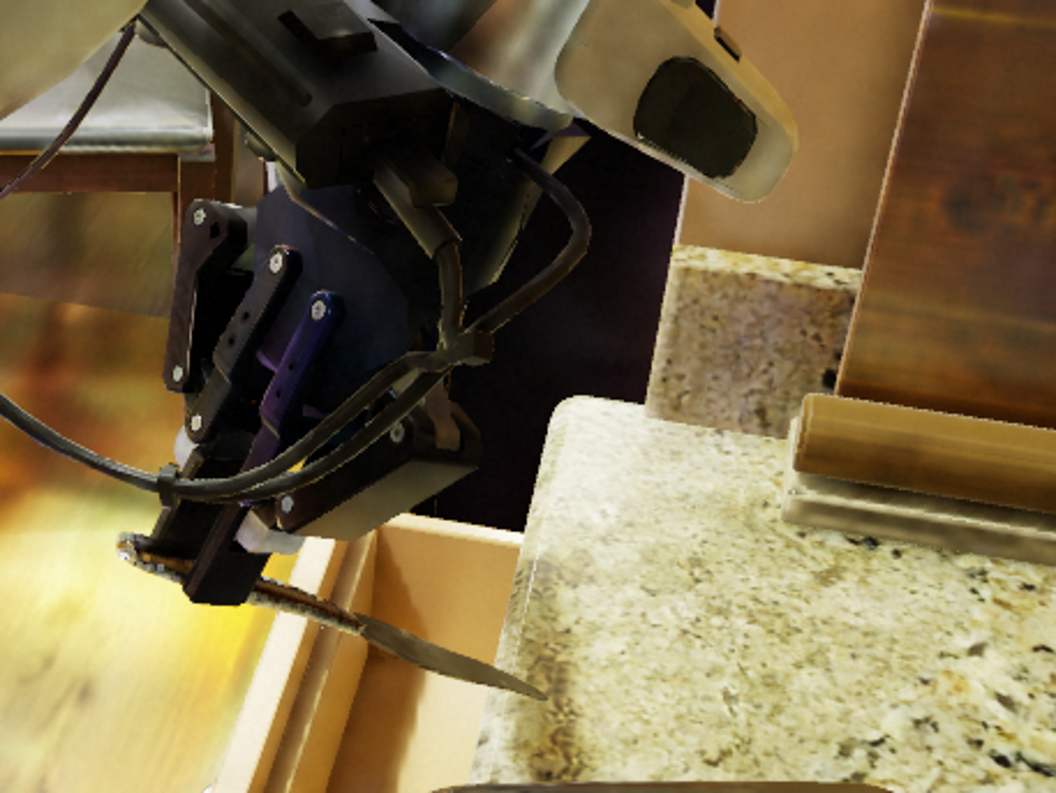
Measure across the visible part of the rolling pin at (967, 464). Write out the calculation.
Actual span: about 4.0 cm
Edge pixels: (962, 498), (974, 418)
Apparent span = sqrt((974 - 962)^2 + (498 - 418)^2) = 81 px
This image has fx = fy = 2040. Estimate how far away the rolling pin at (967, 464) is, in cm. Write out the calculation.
Depth = focal length * actual span / apparent span = 2040 * 4.0 / 81 = 100.7 cm
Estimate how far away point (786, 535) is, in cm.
104.0
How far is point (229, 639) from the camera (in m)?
2.350
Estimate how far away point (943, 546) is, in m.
1.031
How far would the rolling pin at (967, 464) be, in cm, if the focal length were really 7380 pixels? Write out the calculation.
Depth = focal length * actual span / apparent span = 7380 * 4.0 / 81 = 364.4 cm
